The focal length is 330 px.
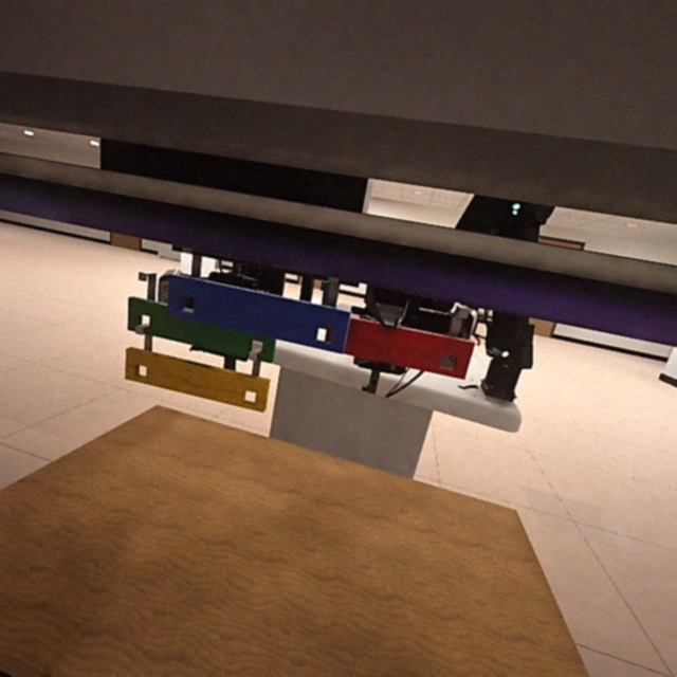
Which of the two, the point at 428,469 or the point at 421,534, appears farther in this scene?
the point at 428,469

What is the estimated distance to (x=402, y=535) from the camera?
0.424 m

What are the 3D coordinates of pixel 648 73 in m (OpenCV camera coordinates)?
(0.109, -0.093, 0.116)

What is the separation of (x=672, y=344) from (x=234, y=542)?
41.3cm

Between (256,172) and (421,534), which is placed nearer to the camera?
(256,172)

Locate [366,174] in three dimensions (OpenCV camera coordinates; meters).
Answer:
(0.013, -0.074, 0.149)

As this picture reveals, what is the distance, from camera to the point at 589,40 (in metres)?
0.118

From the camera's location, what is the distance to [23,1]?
0.161 meters

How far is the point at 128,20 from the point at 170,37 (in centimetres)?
2.3

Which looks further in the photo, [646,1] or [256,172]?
[256,172]

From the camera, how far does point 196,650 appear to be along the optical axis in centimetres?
27.0

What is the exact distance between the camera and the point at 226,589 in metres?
0.320

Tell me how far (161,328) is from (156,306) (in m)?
0.023

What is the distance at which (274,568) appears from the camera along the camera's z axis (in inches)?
13.76

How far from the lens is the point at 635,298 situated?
142 mm

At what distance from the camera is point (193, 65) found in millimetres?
149

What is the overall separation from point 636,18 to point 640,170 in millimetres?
51
